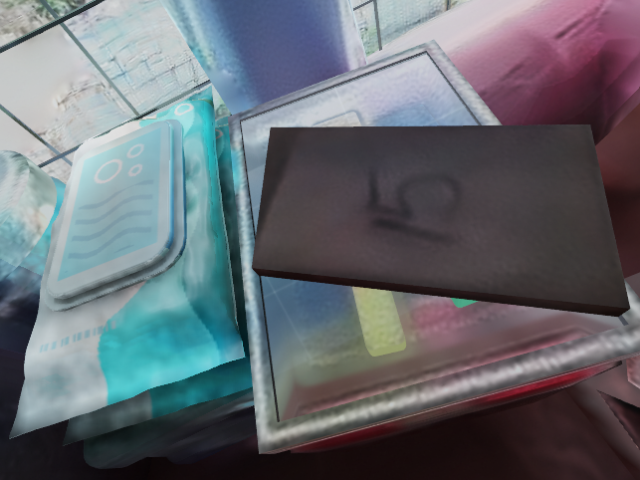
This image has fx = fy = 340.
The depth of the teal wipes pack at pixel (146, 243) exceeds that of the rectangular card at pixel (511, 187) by 3.3cm.
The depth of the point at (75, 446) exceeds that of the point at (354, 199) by 5.3cm.
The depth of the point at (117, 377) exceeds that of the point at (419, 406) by 3.9cm.
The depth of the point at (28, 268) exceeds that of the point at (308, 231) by 4.8cm.
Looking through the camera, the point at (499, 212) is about 10.0cm away.
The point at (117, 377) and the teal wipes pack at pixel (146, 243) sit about 5.1cm from each other.
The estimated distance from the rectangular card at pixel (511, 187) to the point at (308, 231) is 6.4cm.
